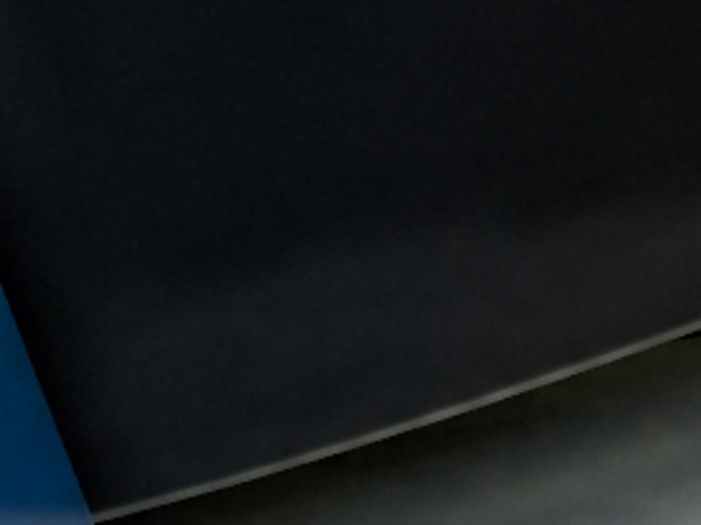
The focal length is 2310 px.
Query: Is the spot at x=144, y=381 less than 20 centimetres away from where the picture was taken?
Result: yes
Query: Camera-wise, the spot at x=332, y=465 or the spot at x=230, y=149, which is closer?
Result: spot at x=230, y=149
Query: Tell me the distance from the viewpoint to the spot at x=31, y=442. (in cm) Leave out the unit.
Result: 16.3
Query: depth of the spot at x=141, y=322
(in cm) Leave out the unit.
Result: 16.9
Query: Please estimate how far the spot at x=230, y=149 lies from the spot at x=19, y=485. (in cm) Leave out the unit.
Result: 2.8
